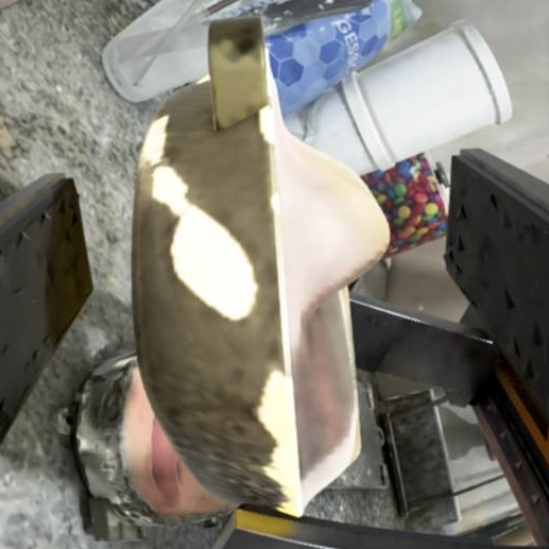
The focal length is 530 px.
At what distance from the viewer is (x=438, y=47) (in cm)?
47.1

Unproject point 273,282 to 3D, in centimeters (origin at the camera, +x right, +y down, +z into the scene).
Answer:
(0.0, 0.1, 5.2)

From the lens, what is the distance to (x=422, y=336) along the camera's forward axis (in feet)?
0.566

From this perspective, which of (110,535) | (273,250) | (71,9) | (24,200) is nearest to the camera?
(273,250)

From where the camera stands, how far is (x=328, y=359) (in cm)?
7.4

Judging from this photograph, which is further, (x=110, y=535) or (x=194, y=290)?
(x=110, y=535)

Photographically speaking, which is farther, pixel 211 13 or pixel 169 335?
pixel 211 13

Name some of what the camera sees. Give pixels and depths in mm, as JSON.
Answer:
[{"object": "brass flask", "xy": [221, 171], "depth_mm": 57}, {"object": "white container", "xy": [409, 83], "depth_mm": 479}]

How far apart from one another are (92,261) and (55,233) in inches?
8.42

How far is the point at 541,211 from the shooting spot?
5.8cm

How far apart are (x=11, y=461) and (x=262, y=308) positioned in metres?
0.192

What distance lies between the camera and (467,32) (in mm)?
455

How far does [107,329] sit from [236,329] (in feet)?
0.787

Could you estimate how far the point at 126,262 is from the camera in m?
0.310

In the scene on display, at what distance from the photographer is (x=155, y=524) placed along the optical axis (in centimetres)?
21.1

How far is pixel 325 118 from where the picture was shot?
20.22 inches

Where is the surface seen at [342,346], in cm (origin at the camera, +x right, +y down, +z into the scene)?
(1.1, 1.2, 8.2)

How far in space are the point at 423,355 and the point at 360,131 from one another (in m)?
0.368
